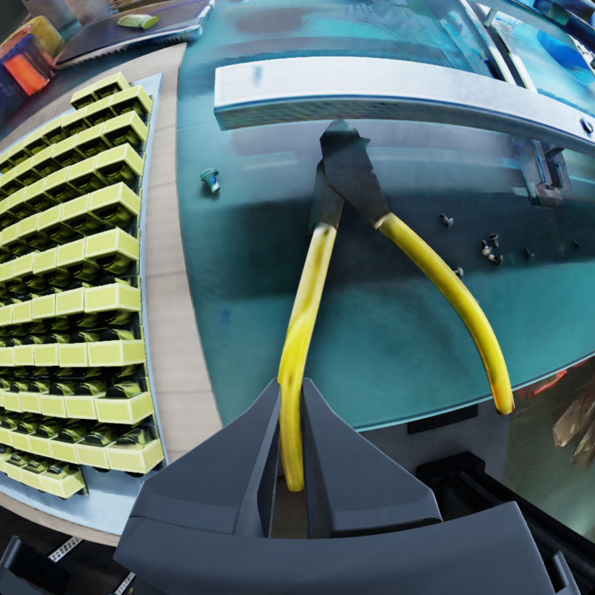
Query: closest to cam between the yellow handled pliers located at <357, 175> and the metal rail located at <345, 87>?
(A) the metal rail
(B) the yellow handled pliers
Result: (A)
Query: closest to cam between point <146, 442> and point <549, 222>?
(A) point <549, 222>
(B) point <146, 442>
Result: (B)
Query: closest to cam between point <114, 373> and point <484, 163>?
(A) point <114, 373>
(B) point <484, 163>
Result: (A)
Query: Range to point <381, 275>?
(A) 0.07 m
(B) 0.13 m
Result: (B)
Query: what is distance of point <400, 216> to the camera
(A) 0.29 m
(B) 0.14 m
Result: (B)
